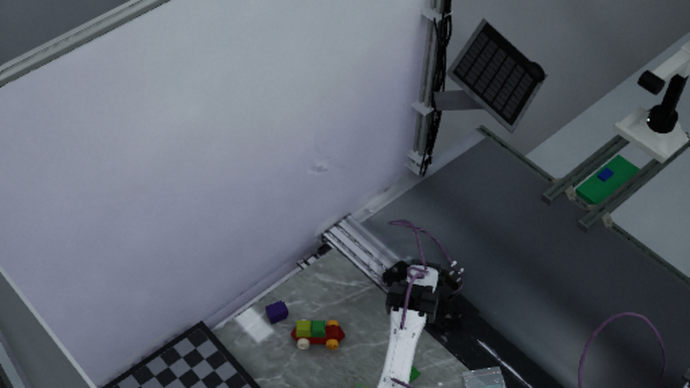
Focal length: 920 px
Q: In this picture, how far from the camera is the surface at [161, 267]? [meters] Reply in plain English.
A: The camera is 1.90 m from the surface at [161, 267].
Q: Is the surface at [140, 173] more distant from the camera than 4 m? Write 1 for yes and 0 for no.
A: 0
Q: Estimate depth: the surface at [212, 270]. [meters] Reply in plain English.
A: I'd estimate 2.05 m.
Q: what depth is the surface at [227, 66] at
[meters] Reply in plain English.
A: That's 1.66 m.
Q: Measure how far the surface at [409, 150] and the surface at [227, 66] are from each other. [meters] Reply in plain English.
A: Close to 0.80 m.
